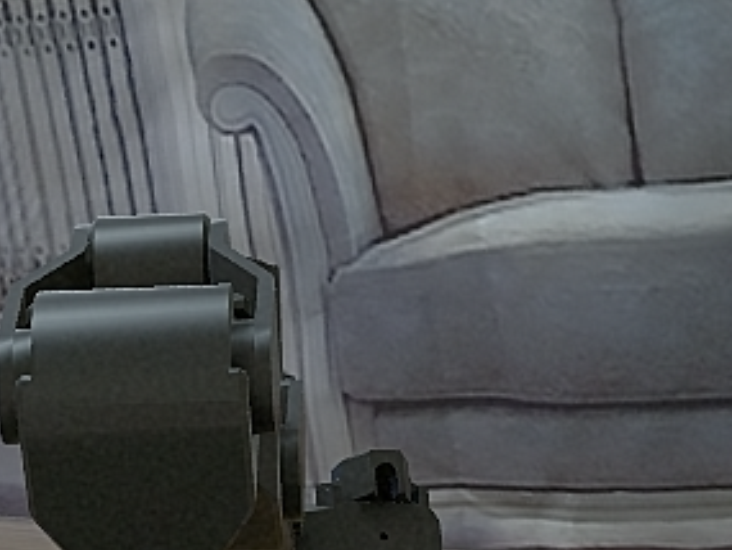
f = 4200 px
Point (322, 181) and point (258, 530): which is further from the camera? That's point (322, 181).
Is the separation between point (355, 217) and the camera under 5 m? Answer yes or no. Yes
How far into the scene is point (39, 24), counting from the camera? About 2.39 m.
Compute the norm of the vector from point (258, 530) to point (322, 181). Around 0.87 m, point to point.
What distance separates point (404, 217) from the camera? Estimated at 2.34 m.
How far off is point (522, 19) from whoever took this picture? Estimated at 2.28 m.
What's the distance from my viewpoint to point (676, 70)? I'd estimate 2.24 m.
